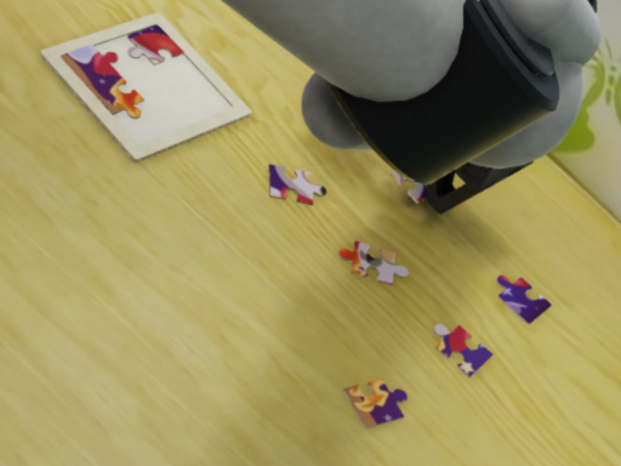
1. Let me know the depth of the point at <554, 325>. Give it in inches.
41.8 inches
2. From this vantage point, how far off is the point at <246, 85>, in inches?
43.8 inches
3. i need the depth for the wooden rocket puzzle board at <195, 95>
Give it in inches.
42.7 inches
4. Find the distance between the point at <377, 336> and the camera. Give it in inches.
39.3 inches
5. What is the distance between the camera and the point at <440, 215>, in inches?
43.1 inches
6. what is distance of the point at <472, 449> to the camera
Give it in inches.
38.0 inches
